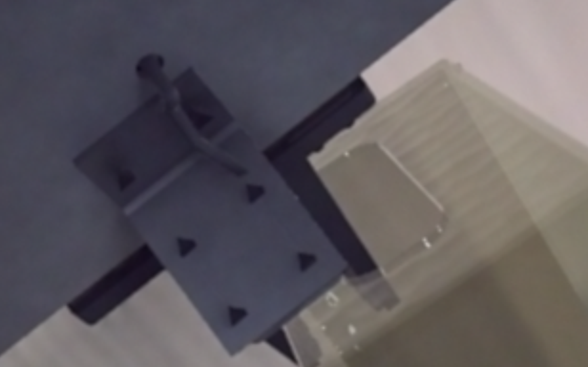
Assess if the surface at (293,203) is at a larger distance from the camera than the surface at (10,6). Yes.
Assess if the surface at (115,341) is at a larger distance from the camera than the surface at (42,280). Yes.
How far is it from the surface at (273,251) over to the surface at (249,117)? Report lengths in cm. 3 cm.
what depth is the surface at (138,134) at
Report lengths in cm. 24 cm.
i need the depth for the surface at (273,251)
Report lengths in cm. 25 cm.
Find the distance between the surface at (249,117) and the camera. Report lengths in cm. 26 cm.
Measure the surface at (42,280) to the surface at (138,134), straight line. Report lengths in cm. 4 cm.
